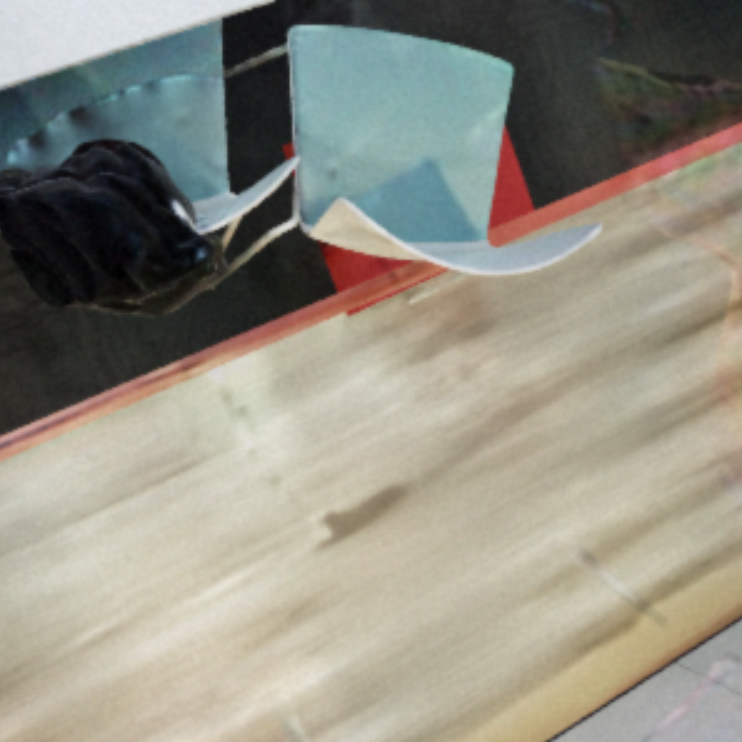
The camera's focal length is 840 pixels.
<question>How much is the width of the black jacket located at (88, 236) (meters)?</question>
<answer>0.25 m</answer>
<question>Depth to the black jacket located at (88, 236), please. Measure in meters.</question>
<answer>0.99 m</answer>
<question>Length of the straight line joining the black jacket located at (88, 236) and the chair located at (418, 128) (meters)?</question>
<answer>0.85 m</answer>
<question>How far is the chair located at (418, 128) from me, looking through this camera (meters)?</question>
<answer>1.63 m</answer>
